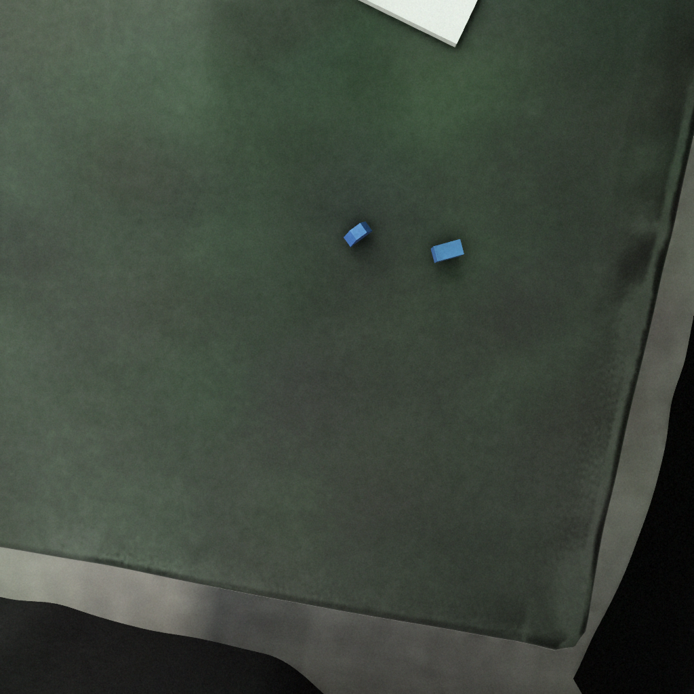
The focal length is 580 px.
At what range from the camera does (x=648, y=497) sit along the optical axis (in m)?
1.237

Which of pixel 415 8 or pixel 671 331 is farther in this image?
pixel 671 331

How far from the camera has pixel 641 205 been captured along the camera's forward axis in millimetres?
467

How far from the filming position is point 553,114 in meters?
0.465

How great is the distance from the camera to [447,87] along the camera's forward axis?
1.523 ft

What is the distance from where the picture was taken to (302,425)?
479 mm

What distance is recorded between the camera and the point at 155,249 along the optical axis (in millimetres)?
471

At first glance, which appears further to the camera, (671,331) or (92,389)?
(671,331)

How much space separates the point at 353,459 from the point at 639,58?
15.53 inches

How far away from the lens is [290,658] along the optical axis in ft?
4.126

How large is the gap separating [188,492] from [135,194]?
0.247 m

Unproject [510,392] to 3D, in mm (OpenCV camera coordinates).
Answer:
(134, 38, 477)

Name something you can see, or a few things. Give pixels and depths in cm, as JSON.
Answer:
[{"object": "blue block", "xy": [442, 254], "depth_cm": 44.4}]

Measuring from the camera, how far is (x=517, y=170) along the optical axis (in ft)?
1.534

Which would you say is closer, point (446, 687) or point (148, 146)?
point (148, 146)

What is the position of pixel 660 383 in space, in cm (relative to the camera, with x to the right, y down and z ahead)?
(66.0, 7.6, 122.4)

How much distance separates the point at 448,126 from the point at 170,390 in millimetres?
310

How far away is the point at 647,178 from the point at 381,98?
223 mm
